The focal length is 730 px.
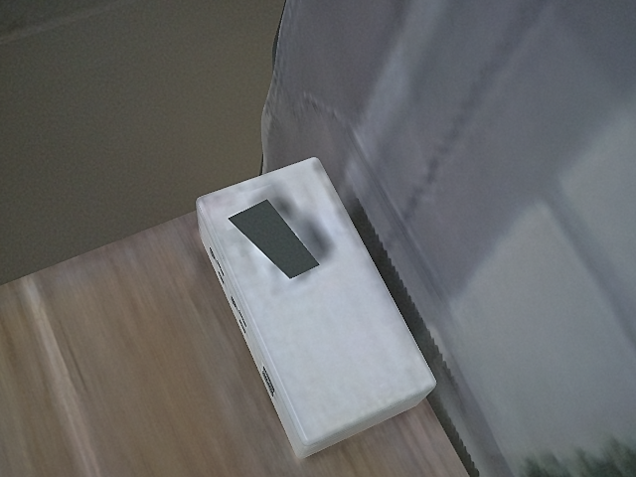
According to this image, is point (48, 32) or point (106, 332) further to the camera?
point (48, 32)

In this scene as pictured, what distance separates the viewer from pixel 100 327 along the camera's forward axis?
1.300 feet

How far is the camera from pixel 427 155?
35.7cm

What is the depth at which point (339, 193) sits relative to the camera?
47.4 cm

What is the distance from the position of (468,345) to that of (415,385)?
0.149 ft

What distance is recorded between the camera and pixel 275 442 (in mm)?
378

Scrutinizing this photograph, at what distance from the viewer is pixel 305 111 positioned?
49.2 cm

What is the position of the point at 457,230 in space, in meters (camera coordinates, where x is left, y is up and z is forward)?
(-0.068, 0.004, 0.356)

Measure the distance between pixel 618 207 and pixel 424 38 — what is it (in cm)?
12.2

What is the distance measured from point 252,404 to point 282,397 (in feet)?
0.159

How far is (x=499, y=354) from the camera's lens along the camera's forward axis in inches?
13.94

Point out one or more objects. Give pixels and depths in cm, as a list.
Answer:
- white box (271, 247): 37.0 cm

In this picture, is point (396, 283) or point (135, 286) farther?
point (396, 283)

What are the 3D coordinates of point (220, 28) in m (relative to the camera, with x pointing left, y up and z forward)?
(0.211, 0.452, 1.575)

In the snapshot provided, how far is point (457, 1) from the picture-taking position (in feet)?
0.985

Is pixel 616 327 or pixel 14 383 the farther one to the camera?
pixel 14 383

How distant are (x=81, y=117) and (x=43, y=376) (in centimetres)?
116.4

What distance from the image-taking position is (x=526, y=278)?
31.8 centimetres
